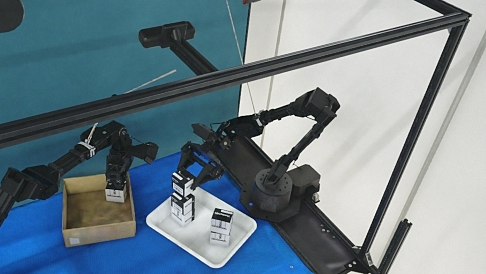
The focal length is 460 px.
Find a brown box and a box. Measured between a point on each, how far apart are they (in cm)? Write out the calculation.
Brown box: at (84, 217), depth: about 144.2 cm
Box: at (180, 180), depth: about 134.4 cm
Gap across the image: about 34.0 cm
Depth gap = 144.2 - 134.4 = 9.8 cm
Total distance = sqrt(gap across the image^2 + depth gap^2) = sqrt(34.0^2 + 9.8^2) = 35.4 cm
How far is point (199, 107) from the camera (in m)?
1.687
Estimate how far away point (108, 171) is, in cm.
135.7
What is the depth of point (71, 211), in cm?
145.5
